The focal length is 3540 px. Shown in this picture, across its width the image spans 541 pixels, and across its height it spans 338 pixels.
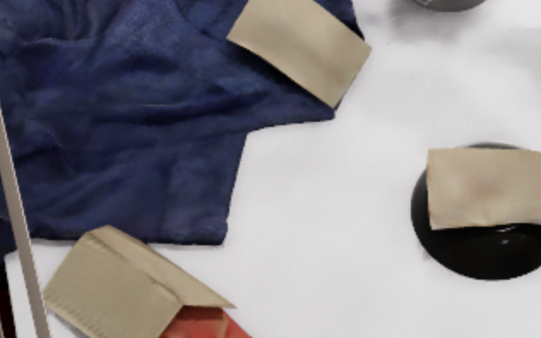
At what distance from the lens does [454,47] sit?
4.541 m

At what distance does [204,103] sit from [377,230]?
278 mm

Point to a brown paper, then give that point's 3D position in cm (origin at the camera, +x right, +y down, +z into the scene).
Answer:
(528, 179), at (31.8, 1.3, 436.8)

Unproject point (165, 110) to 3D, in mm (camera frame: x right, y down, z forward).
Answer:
(-133, -73, 4464)

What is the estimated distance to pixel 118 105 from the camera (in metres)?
4.482

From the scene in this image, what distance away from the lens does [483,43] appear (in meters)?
4.544

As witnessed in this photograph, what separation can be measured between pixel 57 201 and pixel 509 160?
565 millimetres

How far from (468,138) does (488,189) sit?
13.1cm

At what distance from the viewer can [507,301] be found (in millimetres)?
4352

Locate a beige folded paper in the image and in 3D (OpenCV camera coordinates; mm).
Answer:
(132,283), at (-168, 140, 4314)

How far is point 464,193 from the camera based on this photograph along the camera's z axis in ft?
14.291

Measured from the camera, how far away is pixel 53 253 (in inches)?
172.45

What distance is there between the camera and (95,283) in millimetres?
4328

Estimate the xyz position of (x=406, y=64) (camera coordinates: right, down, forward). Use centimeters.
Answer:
(17.4, -13.3, 452.7)

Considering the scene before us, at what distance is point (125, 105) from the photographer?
14.698ft
